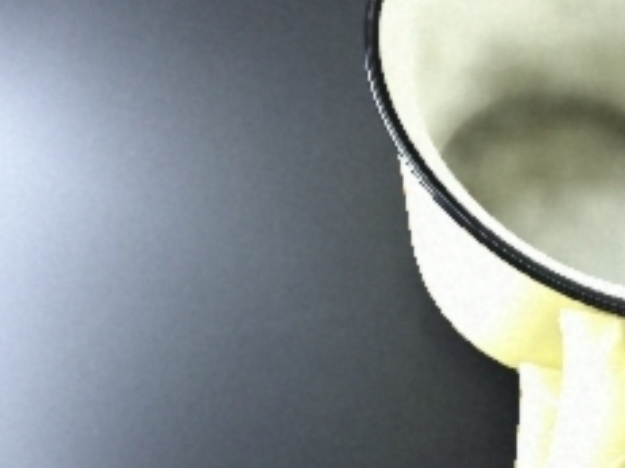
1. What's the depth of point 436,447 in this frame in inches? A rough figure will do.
6in
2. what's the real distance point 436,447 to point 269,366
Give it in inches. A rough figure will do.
2in
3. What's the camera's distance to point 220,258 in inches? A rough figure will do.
7in
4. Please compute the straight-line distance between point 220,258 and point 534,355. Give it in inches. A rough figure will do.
4in
